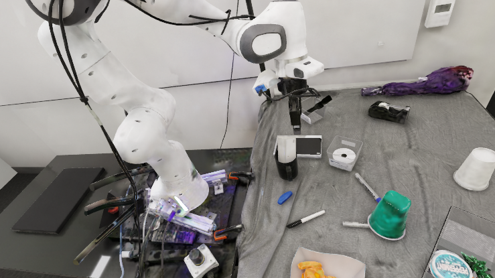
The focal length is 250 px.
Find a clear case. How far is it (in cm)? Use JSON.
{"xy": [465, 230], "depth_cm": 69.8}
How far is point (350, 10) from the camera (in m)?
1.077
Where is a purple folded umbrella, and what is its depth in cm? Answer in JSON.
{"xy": [460, 76], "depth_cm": 107.5}
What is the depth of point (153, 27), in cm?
129.3
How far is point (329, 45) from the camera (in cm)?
119.5
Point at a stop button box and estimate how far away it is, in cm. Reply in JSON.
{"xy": [207, 267], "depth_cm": 72.0}
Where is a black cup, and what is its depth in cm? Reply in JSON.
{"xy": [290, 173], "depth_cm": 88.3}
